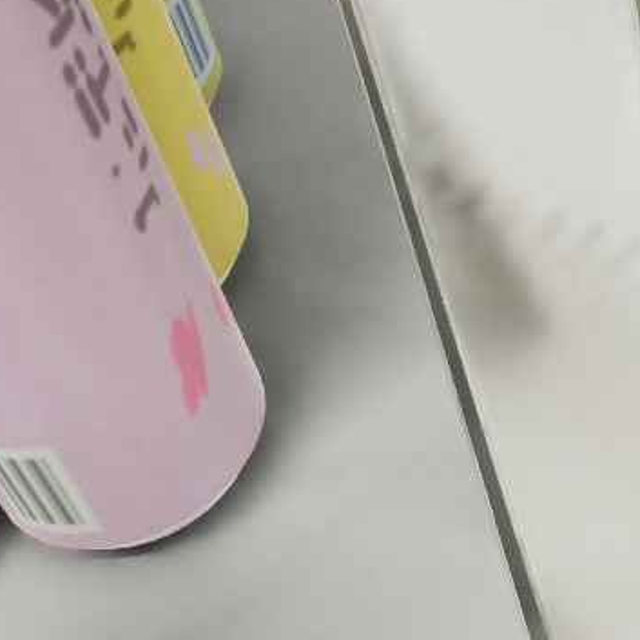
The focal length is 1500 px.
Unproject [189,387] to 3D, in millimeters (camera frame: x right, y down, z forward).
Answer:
(-22, 11, 251)

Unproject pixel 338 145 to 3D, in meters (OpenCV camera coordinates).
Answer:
(0.004, -0.039, 0.344)

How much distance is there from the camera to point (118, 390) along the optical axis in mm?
241

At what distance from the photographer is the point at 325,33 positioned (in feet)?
1.245

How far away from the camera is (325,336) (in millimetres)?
299

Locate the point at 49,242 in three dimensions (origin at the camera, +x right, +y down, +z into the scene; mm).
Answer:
(-40, -11, 221)

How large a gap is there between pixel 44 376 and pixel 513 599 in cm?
8.3

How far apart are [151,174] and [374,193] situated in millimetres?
98

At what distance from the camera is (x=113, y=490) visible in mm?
253

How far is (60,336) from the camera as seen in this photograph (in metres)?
0.231

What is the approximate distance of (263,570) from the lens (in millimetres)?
260

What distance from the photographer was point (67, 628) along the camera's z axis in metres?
0.263

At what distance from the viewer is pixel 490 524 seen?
9.98 inches

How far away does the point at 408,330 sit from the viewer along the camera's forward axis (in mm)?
294
